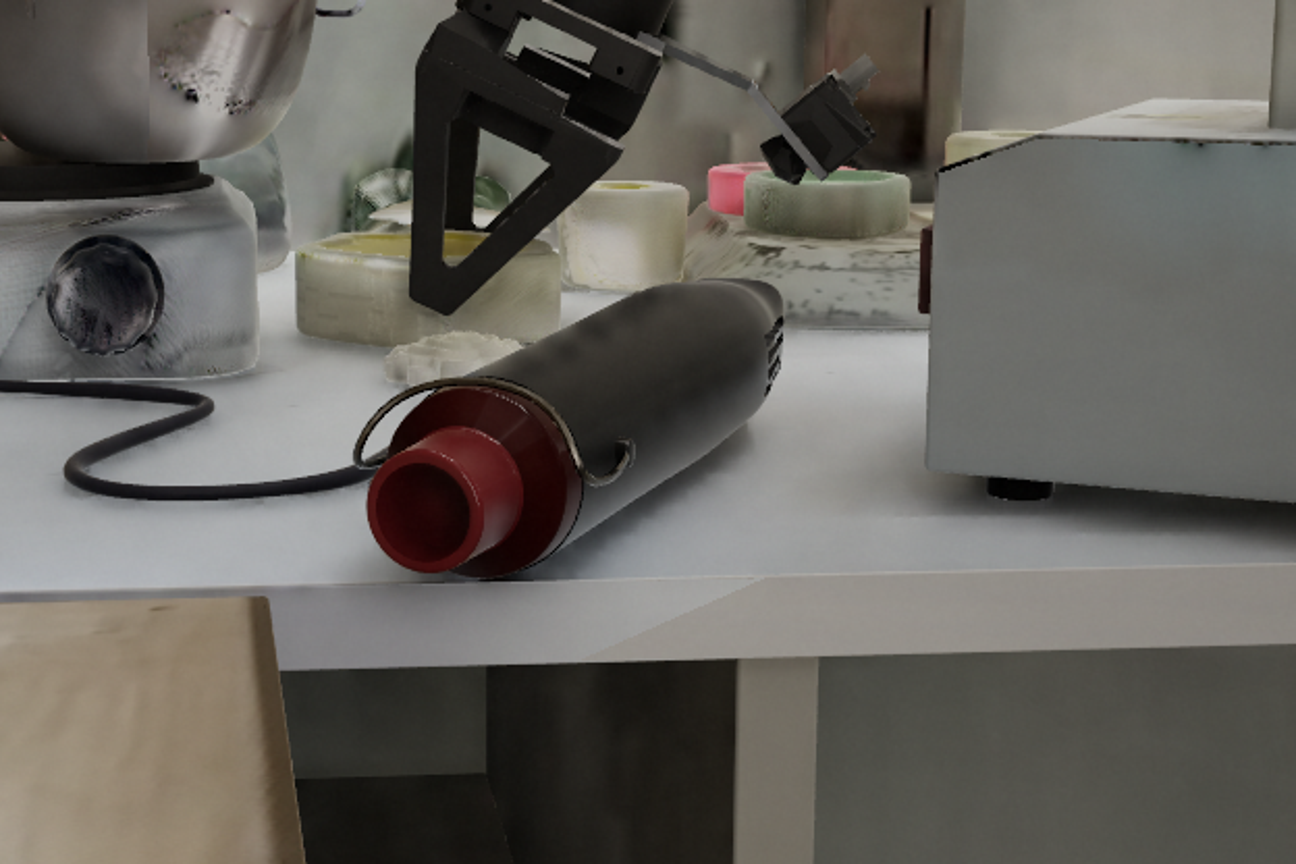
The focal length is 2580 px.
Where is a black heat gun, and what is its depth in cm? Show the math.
Pixel: (613, 437)
Endpoints: (544, 337), (617, 510)
Apparent size = √((617 - 544)² + (510 - 337)²) = 188 px
Actual size ≈ 4.2 cm
Distance from the camera = focal length · actual size / apparent size = 2580 · 4.2 / 188 = 57.6 cm
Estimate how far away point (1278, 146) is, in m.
0.559
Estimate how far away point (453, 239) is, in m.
0.890
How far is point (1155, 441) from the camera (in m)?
0.581
